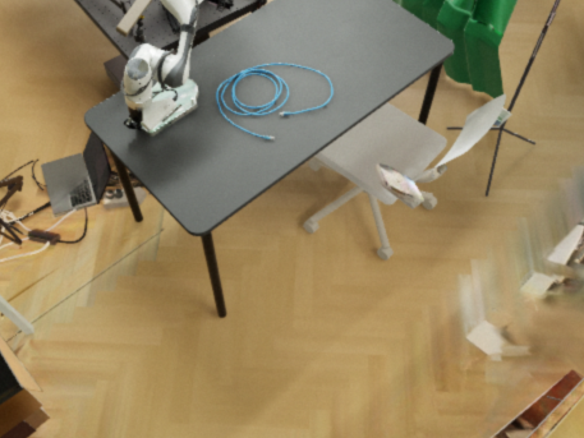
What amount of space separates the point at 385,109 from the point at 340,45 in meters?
0.37

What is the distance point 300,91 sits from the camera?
2371mm

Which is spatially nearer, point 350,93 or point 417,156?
point 350,93

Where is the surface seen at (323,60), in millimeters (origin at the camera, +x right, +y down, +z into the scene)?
(123, -611, 2456)

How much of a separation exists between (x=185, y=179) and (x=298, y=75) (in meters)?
0.62

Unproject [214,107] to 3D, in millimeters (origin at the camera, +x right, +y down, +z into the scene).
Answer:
(-285, -406, 2322)

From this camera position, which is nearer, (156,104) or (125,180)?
(156,104)

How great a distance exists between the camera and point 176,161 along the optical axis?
86.32 inches

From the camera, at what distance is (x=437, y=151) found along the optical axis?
2.63 m

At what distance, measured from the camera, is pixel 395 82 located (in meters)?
2.40

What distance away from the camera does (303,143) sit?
2241mm

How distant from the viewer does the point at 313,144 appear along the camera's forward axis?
2239mm

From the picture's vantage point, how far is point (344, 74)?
241.8 centimetres

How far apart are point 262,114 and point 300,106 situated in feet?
0.48

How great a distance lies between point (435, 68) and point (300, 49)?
54.5cm

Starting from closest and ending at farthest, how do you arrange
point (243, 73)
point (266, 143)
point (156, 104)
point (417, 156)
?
point (156, 104) < point (266, 143) < point (243, 73) < point (417, 156)

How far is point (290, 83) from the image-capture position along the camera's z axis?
2.39 metres
